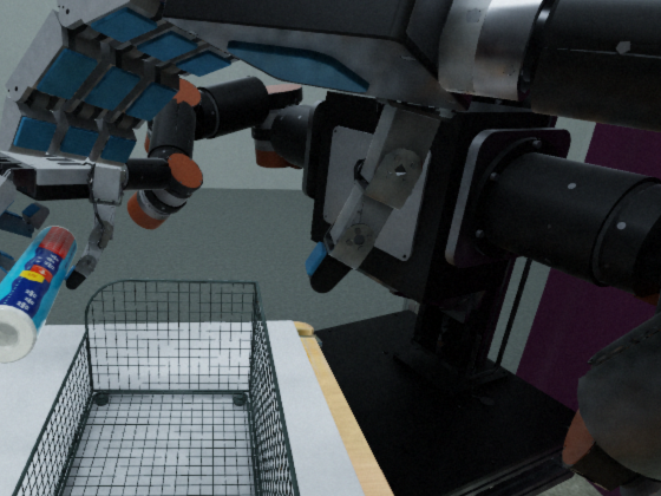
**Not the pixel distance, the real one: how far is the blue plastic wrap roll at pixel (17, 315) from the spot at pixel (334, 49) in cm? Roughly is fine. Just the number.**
37

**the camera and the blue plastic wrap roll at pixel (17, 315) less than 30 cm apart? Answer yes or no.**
no

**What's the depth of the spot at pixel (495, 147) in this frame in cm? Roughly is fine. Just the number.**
70

